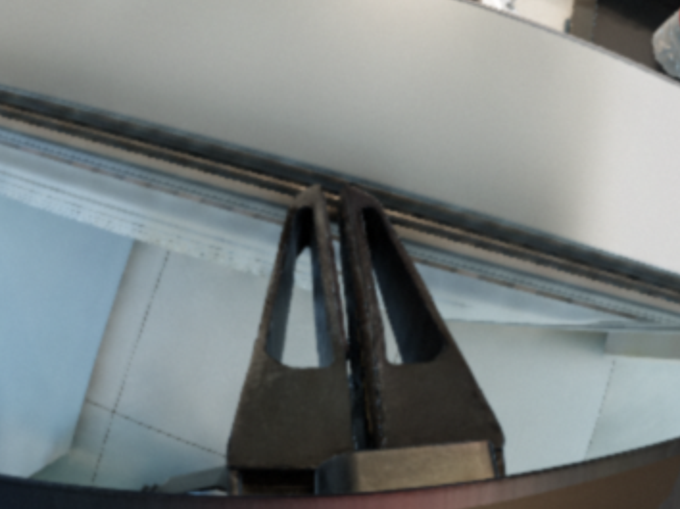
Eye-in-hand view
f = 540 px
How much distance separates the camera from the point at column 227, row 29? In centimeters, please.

Roughly 12 cm.

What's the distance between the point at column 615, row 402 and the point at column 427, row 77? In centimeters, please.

Somewhere around 147 cm.

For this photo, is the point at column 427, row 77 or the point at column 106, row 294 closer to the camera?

The point at column 427, row 77 sits closer.

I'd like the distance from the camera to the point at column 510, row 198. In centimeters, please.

Roughly 12 cm from the viewpoint.

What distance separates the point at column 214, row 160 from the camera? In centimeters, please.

The depth is 13 cm.

